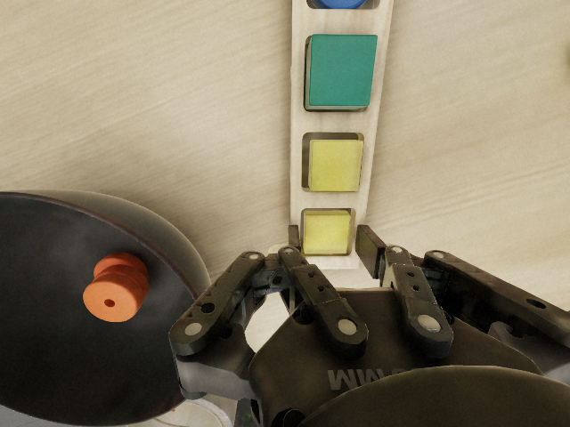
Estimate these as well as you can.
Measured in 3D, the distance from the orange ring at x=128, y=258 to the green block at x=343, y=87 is 19.3cm.
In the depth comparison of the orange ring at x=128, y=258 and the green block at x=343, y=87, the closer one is the green block.
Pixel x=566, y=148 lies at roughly 16.3cm from the camera.
